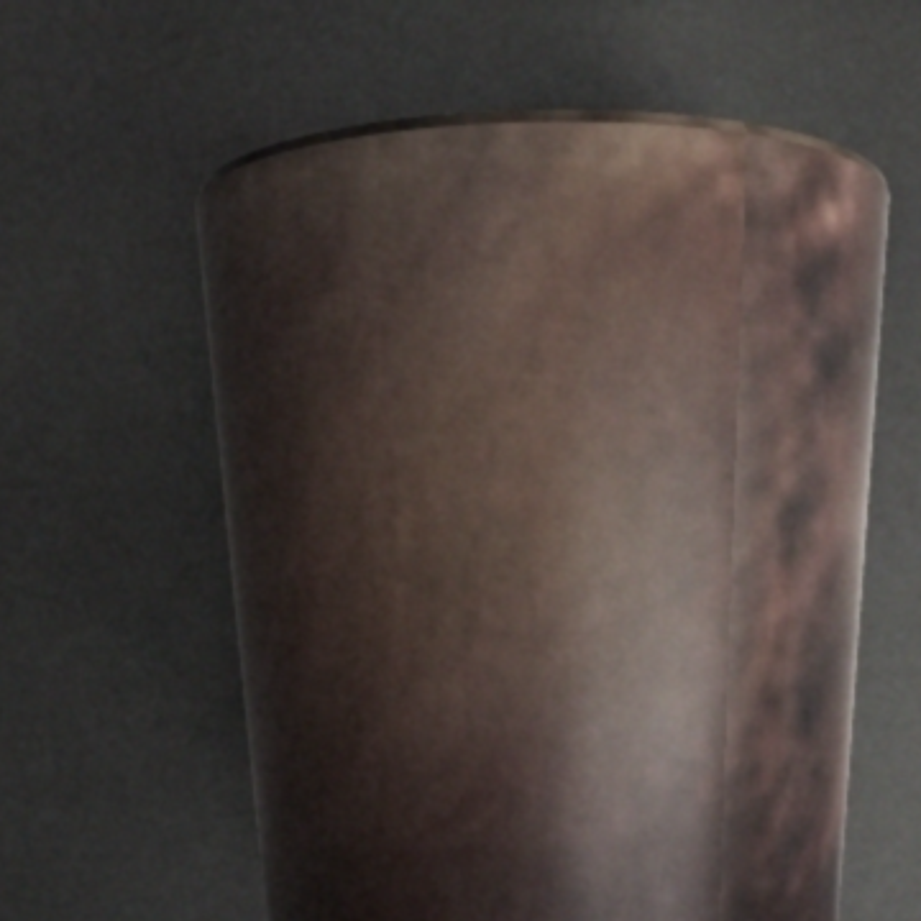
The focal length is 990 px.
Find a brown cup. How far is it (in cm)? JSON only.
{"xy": [574, 605], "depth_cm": 8.9}
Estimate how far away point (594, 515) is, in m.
0.088
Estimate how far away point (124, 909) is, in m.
0.169
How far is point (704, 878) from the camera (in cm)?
9.6
